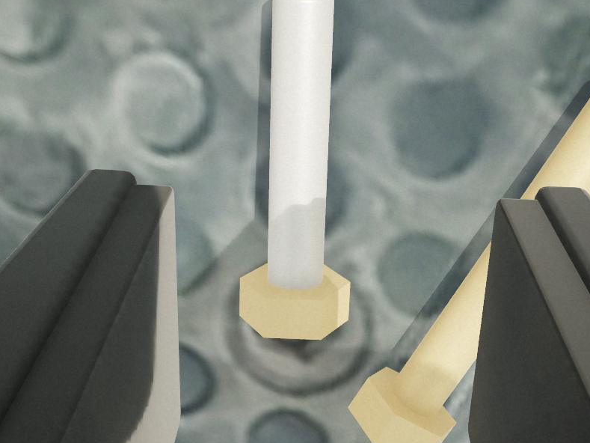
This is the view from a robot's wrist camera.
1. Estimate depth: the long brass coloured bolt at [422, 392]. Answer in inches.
5.3 inches
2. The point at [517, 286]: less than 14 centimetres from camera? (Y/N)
Y
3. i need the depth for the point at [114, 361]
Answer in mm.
52 millimetres
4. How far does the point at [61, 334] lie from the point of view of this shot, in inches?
2.0 inches
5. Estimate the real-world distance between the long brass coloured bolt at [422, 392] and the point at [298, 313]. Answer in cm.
2.4 centimetres
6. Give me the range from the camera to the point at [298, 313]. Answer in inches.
4.9 inches
